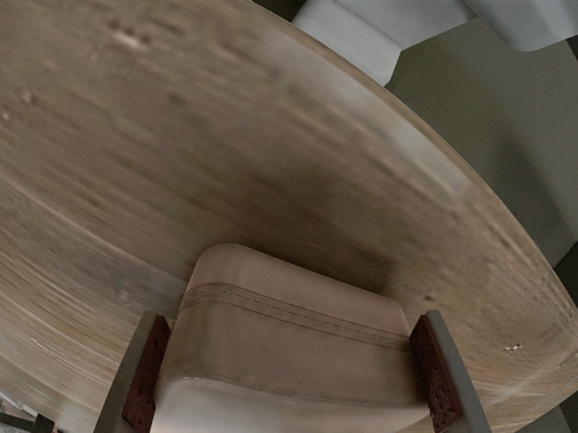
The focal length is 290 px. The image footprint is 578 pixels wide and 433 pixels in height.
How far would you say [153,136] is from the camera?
0.264ft

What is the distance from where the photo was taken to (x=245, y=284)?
86mm

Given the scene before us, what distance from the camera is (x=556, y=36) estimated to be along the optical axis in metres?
0.184

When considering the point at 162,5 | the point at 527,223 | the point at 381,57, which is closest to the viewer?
the point at 162,5

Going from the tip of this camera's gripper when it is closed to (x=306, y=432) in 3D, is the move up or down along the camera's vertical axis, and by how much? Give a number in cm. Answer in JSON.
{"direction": "down", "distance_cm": 3.3}

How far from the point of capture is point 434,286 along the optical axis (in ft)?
0.374

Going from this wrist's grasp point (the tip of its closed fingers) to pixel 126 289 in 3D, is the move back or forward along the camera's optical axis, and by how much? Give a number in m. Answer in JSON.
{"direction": "forward", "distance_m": 0.020}

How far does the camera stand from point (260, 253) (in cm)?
10.2

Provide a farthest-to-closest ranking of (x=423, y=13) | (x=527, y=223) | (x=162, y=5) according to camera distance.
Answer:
(x=527, y=223), (x=423, y=13), (x=162, y=5)

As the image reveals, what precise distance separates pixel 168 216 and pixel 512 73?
1249mm

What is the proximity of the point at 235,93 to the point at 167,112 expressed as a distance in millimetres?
21

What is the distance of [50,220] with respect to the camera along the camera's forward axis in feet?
0.316

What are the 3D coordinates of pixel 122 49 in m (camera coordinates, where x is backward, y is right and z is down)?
(-0.066, -0.049, -0.049)

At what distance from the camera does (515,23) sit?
8.16 inches

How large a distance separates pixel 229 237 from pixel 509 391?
33.6 cm

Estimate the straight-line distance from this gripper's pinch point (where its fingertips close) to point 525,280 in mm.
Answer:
126

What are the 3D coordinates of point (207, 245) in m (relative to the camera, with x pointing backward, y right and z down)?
(-0.102, -0.029, 0.010)

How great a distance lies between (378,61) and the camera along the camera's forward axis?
1.394ft

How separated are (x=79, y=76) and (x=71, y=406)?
0.396 m

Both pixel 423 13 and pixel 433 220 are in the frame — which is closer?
pixel 433 220

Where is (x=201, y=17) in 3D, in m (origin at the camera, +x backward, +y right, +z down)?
(-0.063, -0.023, -0.053)

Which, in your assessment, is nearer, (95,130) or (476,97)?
(95,130)

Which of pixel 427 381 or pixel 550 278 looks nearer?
pixel 427 381

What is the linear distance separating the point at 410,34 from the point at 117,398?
53.7cm

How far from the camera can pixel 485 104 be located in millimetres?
860

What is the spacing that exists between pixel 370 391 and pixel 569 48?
1532mm

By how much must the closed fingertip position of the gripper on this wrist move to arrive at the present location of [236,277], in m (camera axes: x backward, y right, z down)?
(0.008, -0.017, -0.022)
